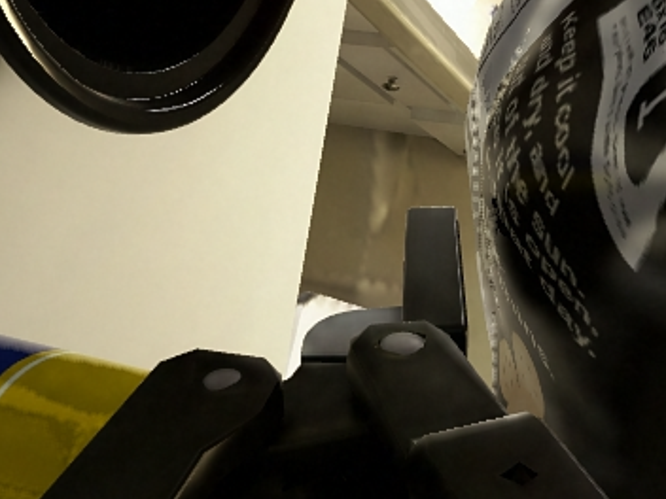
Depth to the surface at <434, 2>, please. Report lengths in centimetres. 151.2 cm
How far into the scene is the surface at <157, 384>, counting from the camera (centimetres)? 11.7 cm
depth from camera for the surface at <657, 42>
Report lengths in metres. 0.115 m
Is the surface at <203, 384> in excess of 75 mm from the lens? Yes
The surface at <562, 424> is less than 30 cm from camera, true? Yes
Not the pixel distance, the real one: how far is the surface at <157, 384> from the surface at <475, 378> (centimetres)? 3.2 cm
